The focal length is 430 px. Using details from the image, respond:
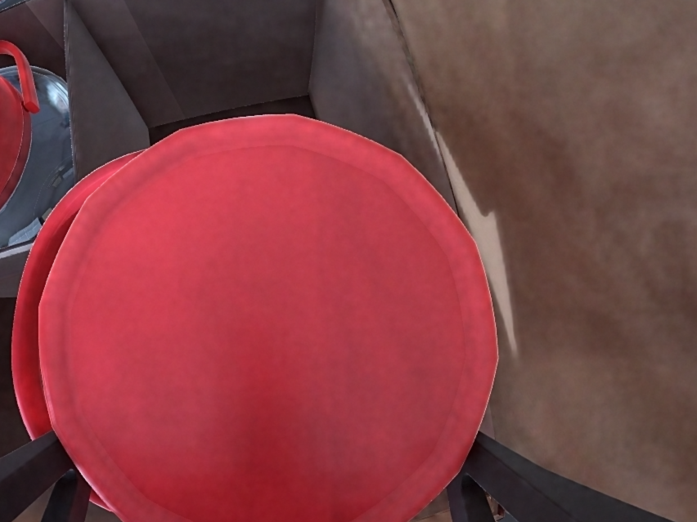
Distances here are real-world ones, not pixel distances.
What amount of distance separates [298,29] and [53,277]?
32.8cm

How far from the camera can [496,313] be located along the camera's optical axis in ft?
0.54

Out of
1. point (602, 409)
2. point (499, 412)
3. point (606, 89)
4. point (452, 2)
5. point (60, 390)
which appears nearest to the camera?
point (60, 390)

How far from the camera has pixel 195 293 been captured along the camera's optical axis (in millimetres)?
85

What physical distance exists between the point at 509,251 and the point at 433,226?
70 mm

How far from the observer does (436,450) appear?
0.09 metres

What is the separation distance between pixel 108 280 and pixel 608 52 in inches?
5.24

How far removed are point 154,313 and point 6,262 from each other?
193 mm

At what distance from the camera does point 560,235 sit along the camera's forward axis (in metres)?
0.13

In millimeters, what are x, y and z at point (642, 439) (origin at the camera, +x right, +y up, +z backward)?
(90, -50, -101)

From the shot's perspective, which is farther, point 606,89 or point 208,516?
point 606,89

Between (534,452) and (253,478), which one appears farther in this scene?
(534,452)

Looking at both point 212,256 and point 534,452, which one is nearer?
point 212,256

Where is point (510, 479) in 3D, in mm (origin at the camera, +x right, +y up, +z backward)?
(35, -44, -77)

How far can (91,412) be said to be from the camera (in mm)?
75

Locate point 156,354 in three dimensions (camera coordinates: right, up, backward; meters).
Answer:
(-0.039, -0.019, -0.081)

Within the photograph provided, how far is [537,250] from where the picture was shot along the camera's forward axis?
0.466ft

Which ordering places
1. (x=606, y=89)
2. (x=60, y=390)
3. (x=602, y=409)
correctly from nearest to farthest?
(x=60, y=390), (x=606, y=89), (x=602, y=409)

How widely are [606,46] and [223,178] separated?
103 millimetres

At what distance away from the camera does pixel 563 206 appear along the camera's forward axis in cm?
12.6

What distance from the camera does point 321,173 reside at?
0.10 m

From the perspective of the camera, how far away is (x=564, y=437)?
13.3 centimetres

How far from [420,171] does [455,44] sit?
6.6 centimetres
